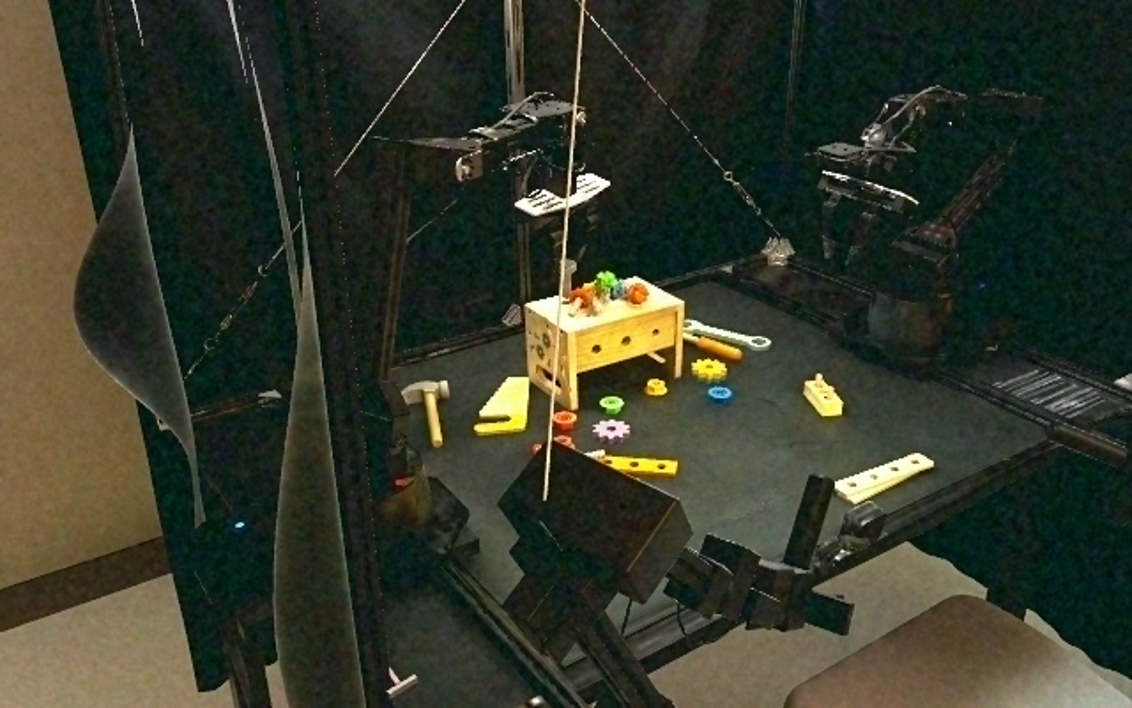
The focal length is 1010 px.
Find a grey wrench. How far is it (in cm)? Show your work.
Position in the image: (715, 333)
Opposite edges: (688, 326), (771, 346)
Size in pixels = √((771 − 688)² + (346 − 326)²) = 85 px
Physical size ≈ 15.0 cm
Depth = focal length × physical size ÷ size in pixels = 1010 × 15.0 ÷ 85 = 178.2 cm
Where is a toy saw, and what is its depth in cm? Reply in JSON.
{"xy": [503, 400], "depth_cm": 149.8}
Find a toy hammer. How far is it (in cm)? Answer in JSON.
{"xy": [430, 395], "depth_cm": 148.7}
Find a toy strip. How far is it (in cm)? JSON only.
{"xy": [648, 469], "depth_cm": 132.1}
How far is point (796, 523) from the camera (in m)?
0.869
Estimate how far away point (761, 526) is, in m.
1.215
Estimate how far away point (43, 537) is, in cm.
218.4
